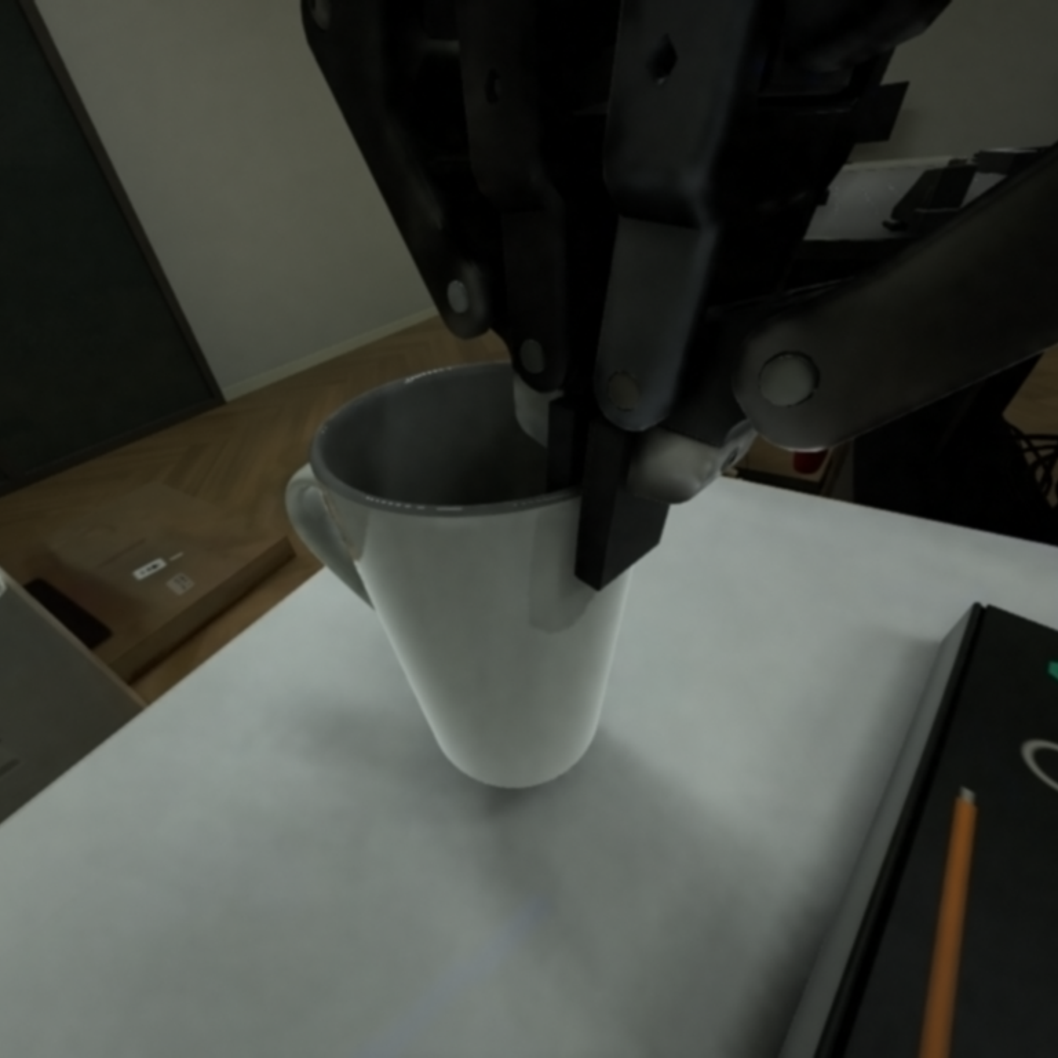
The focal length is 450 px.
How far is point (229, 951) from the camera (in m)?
0.158
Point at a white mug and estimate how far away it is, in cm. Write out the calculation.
Location: (438, 485)
Edge pixels: (369, 390), (586, 750)
Apparent size = sqrt((586 - 369)^2 + (750 - 390)^2) = 420 px
Actual size: about 13.7 cm
Depth = focal length * actual size / apparent size = 450 * 13.7 / 420 = 14.7 cm
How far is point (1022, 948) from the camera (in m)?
0.121
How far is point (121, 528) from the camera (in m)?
1.519
